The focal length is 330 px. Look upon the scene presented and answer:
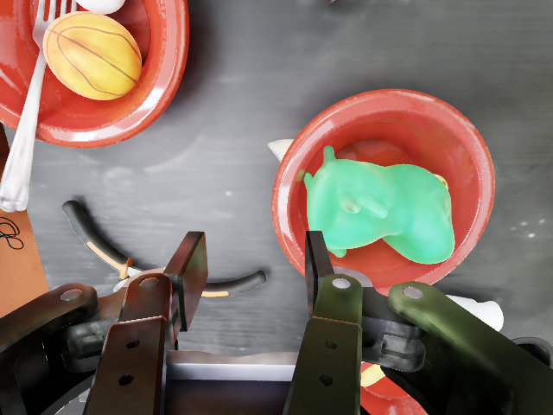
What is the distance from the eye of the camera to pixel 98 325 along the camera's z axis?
0.287 ft

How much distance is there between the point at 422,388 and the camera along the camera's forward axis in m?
0.086

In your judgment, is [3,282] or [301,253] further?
[3,282]

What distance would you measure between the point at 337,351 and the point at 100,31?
25.2 centimetres

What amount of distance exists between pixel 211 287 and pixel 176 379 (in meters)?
0.276

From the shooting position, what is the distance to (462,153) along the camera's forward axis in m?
0.252

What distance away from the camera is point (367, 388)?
0.398 m

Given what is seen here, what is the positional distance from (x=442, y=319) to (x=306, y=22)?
0.255 m

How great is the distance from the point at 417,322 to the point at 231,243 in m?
0.263

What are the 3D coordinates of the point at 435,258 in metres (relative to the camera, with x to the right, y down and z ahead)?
(0.124, 0.040, 0.258)

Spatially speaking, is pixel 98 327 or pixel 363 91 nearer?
pixel 98 327

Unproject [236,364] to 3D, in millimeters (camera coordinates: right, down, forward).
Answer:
(-8, 31, 66)

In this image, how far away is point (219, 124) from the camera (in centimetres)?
29.1

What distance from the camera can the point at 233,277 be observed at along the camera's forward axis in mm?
346

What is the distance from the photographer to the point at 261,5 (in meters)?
0.260

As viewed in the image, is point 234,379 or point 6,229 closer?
point 234,379

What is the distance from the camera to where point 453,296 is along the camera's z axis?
33.9 centimetres
